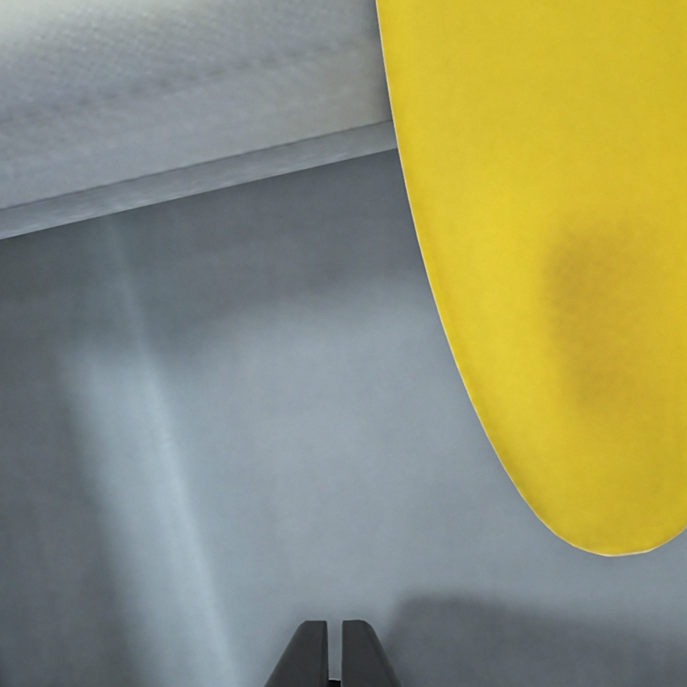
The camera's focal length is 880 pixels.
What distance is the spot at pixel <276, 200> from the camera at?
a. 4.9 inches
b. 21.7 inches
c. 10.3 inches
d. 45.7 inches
a
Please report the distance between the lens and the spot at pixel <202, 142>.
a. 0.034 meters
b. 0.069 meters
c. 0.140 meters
b
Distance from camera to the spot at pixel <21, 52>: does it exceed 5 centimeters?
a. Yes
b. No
a
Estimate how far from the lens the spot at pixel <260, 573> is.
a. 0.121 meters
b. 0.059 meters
a
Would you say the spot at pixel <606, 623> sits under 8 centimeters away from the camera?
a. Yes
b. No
b
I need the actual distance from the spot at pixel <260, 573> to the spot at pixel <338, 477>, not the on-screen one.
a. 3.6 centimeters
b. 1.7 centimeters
b
